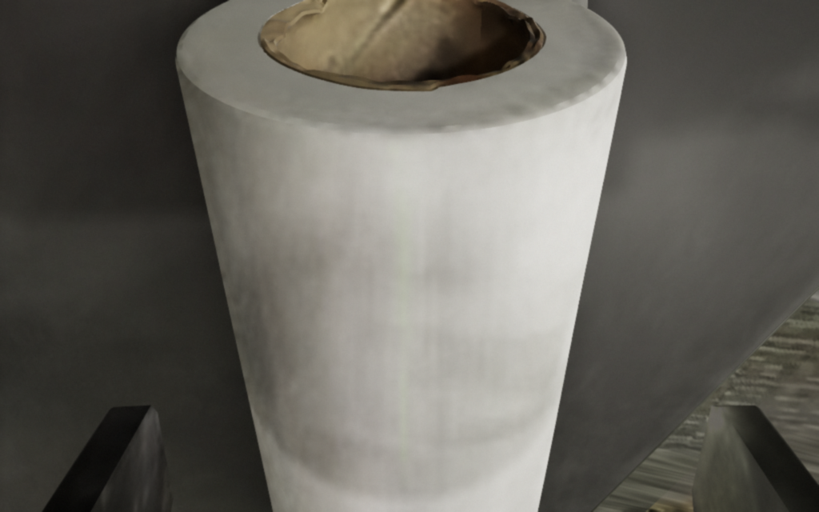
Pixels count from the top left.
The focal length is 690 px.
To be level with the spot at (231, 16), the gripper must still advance 12 millimetres.
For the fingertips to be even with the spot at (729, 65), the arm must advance 46 millimetres.
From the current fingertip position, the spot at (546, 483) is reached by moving 41 millimetres right, 89 millimetres down and 76 millimetres forward.
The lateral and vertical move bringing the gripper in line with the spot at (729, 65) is 62 millimetres right and 51 millimetres up.
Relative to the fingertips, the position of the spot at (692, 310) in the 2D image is higher.
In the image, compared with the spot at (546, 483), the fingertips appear higher.
